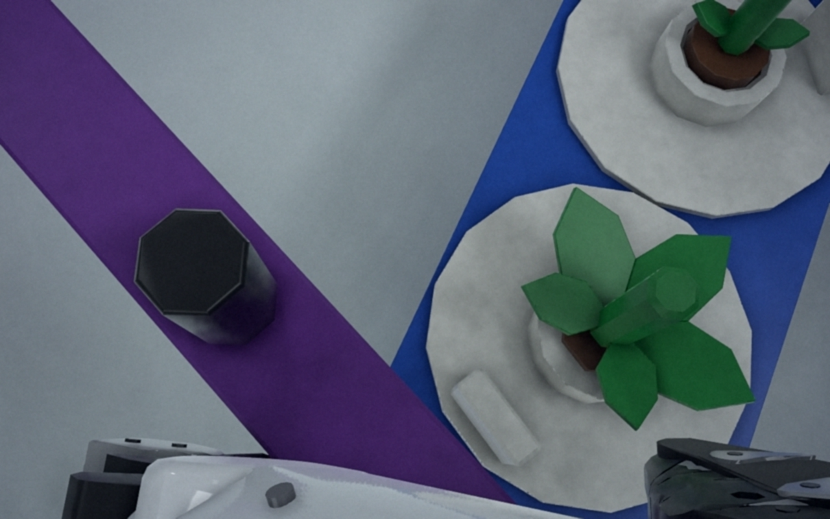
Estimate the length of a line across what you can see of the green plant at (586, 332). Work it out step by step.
Actual span ≈ 10.4 cm
Opposite edges: (555, 187), (625, 508)
Apparent span = sqrt((625 - 555)^2 + (508 - 187)^2) = 329 px
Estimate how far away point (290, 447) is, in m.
0.127
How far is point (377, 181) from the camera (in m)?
0.388
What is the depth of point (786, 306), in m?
0.243
